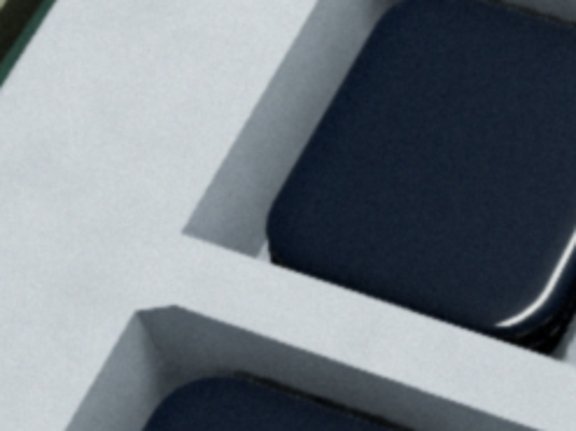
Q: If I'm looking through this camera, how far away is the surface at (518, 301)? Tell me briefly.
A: The surface at (518, 301) has a depth from the camera of 423 millimetres.
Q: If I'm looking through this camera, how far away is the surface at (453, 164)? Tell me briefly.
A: The surface at (453, 164) has a depth from the camera of 436 millimetres.
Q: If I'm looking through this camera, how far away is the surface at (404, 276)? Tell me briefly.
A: The surface at (404, 276) has a depth from the camera of 427 millimetres.
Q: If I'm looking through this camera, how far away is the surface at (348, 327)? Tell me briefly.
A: The surface at (348, 327) has a depth from the camera of 418 millimetres.
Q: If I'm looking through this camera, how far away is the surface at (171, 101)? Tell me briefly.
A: The surface at (171, 101) has a depth from the camera of 439 millimetres.
